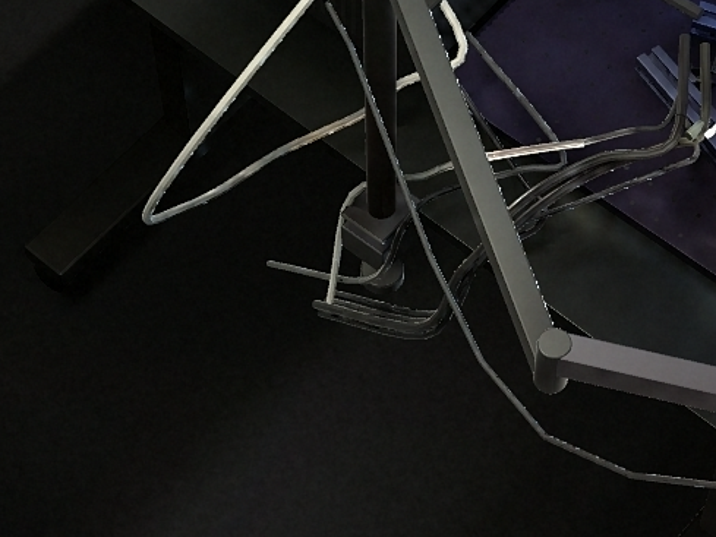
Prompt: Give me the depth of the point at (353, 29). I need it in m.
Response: About 2.00 meters.

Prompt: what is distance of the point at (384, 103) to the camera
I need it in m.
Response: About 1.77 meters.

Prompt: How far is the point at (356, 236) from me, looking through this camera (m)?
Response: About 1.94 meters.

